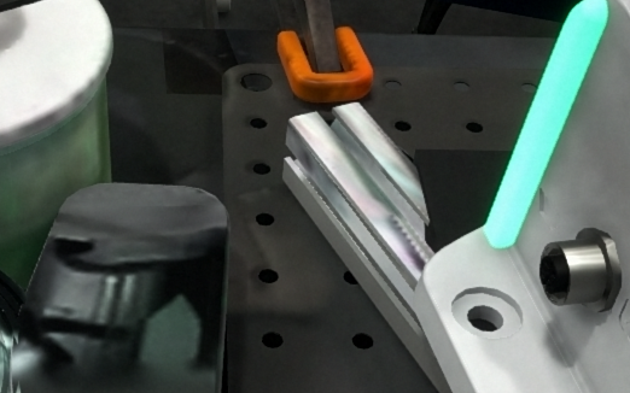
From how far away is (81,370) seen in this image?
0.782 feet

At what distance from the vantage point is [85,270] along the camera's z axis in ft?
0.867

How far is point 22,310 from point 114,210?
43 mm

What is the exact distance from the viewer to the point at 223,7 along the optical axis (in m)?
1.970

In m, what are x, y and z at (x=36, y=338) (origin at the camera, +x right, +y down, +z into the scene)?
(-0.068, 0.035, 0.245)

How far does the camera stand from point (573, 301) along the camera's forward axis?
21.9 centimetres

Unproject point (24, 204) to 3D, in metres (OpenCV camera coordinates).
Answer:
(-0.082, 0.002, 0.285)

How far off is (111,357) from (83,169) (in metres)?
0.077

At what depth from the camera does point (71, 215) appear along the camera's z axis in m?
0.280

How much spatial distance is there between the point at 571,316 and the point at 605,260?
25 mm

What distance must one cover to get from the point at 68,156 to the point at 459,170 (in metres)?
0.112

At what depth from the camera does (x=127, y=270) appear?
0.871 feet

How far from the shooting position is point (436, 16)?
1.413 m

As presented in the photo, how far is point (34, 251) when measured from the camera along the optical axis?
29.8cm

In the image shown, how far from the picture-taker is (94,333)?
0.248 metres

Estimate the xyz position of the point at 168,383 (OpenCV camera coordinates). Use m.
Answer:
(-0.034, 0.044, 0.238)
